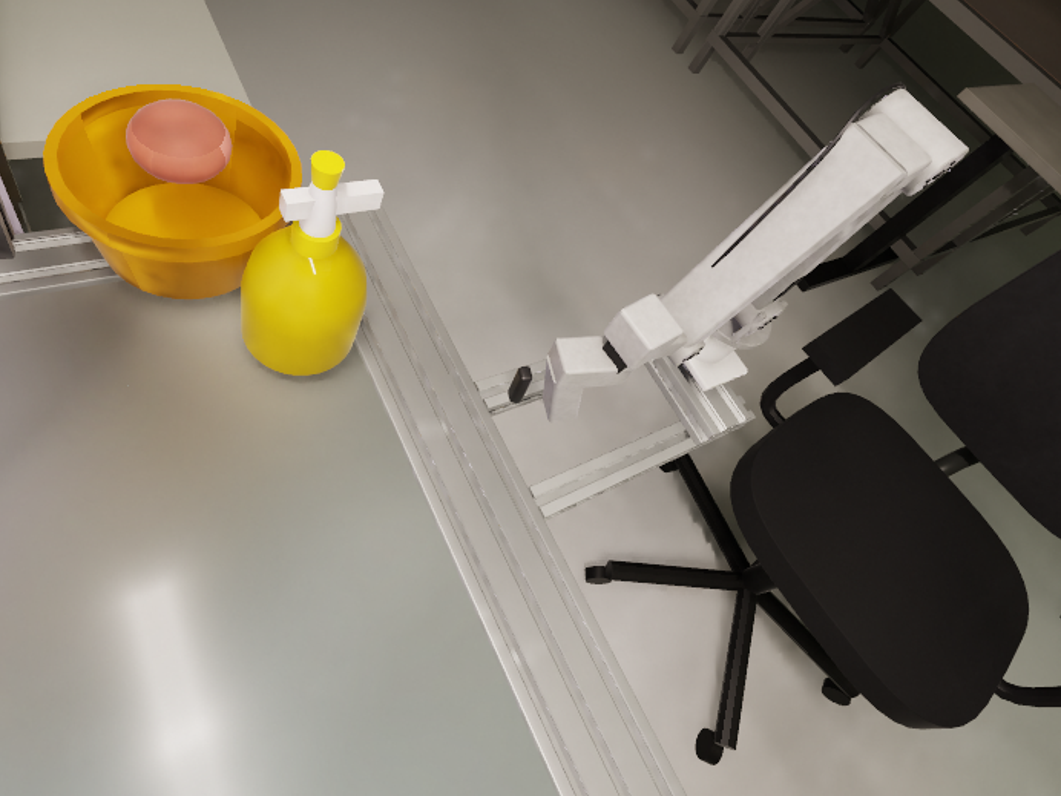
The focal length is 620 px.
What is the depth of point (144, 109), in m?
0.46
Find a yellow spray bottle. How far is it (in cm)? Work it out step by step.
Location: (281, 321)
Endpoints: (256, 245), (366, 282)
Apparent span = √((366 − 256)² + (282 − 245)²) = 116 px
True span ≈ 8.6 cm
Distance = focal length × true span ÷ apparent span = 620 × 8.6 ÷ 116 = 46.0 cm
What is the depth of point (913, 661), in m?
0.92
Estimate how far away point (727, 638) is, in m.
1.37
